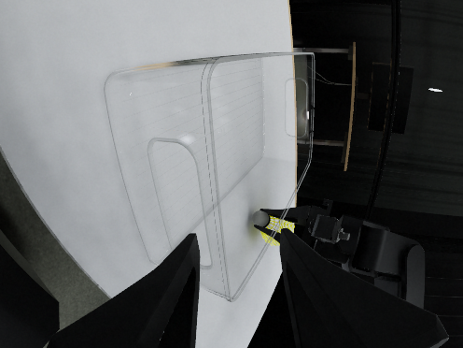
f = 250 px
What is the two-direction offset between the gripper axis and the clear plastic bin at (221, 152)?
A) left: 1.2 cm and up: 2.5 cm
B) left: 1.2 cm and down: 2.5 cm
B
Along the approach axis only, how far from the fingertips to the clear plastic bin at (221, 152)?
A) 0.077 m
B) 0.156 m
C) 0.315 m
B
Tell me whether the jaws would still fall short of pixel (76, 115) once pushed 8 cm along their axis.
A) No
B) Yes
A
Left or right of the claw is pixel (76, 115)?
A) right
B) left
B
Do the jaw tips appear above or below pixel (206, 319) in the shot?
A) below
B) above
B
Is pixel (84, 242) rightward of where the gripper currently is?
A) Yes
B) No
B
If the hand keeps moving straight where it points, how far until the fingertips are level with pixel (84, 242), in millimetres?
14 mm
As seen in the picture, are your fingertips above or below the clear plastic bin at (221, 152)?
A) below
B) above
A
